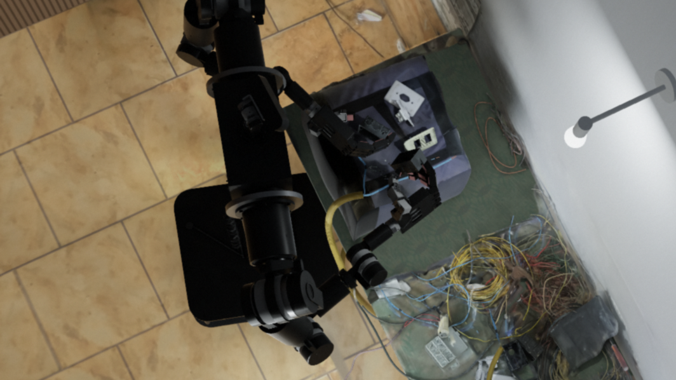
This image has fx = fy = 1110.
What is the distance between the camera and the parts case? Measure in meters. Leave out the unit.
4.03
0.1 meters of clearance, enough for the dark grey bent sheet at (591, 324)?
no
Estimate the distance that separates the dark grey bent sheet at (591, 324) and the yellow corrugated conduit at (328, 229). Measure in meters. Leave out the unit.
1.01
